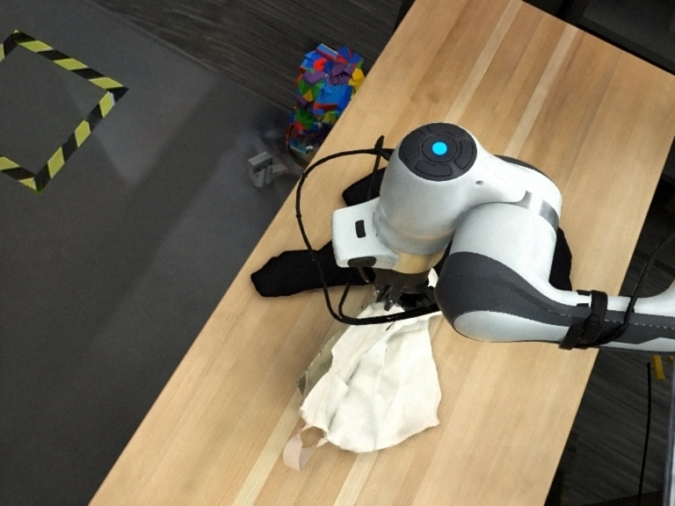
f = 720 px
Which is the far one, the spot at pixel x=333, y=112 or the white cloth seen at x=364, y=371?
The spot at pixel x=333, y=112, it's more distant.
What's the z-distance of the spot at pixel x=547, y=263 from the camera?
It's roughly 0.66 meters from the lens.
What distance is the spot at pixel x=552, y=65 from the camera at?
That's 1.49 meters.
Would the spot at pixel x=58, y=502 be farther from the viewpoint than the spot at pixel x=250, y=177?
No.
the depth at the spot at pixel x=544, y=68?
Around 1.49 meters.
